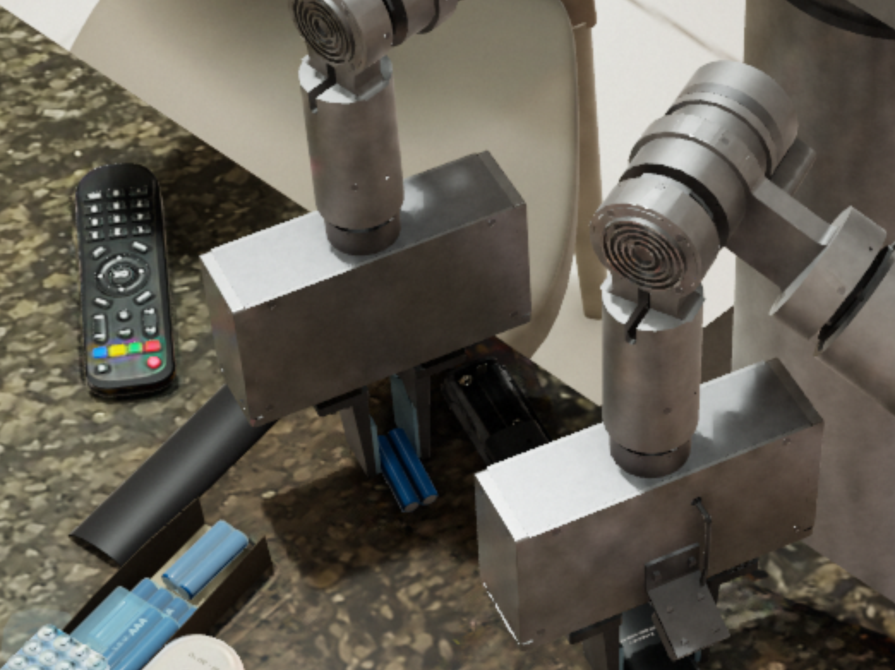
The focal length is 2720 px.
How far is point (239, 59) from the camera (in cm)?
210.6
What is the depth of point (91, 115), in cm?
159.7
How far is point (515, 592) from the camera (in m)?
1.200
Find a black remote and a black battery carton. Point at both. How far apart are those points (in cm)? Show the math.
Black remote: pixel (129, 297), depth ≈ 147.8 cm
Black battery carton: pixel (210, 602), depth ≈ 133.6 cm
Difference in the image plane ≈ 16.4 cm
Depth difference = 147.8 - 133.6 = 14.2 cm
Distance = sqrt(difference in the image plane^2 + depth difference^2) = sqrt(16.4^2 + 14.2^2) = 21.7 cm
